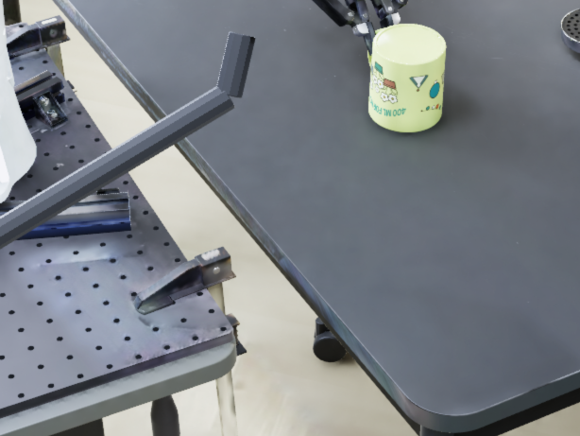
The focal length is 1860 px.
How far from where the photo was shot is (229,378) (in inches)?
78.15

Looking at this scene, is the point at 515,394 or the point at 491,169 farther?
the point at 491,169

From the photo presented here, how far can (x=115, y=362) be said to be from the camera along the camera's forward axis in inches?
71.02

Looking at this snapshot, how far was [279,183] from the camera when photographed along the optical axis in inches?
81.70

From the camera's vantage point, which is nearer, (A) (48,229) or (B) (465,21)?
(A) (48,229)

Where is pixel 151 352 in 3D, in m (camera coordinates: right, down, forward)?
(-0.135, 0.131, 1.814)

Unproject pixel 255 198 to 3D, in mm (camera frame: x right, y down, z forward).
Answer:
(-38, -22, 2055)

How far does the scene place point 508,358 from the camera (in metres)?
1.842

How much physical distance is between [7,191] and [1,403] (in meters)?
0.273

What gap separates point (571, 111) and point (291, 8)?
40.5 centimetres

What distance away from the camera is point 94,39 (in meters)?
2.340

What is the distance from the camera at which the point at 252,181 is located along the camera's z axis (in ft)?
6.824

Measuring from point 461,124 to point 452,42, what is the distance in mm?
177

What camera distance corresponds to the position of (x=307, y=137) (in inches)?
84.43

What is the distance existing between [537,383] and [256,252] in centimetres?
137.3

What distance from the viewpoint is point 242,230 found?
125.86 inches

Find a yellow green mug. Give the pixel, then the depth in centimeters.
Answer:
(413, 64), 208.8 centimeters

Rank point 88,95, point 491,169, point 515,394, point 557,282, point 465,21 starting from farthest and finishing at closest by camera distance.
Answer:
point 88,95 → point 465,21 → point 491,169 → point 557,282 → point 515,394
